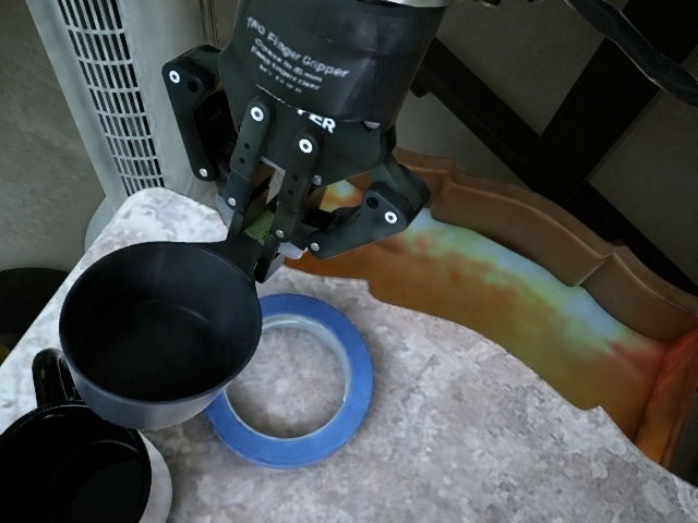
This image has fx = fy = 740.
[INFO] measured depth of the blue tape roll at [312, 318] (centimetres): 47.8
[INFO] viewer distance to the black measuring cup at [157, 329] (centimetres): 36.1
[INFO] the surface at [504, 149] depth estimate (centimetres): 110.4
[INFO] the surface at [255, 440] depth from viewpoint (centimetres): 44.5
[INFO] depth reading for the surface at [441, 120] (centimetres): 123.8
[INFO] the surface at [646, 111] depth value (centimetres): 89.8
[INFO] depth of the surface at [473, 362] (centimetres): 50.5
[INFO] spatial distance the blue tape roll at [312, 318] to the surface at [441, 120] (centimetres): 82.7
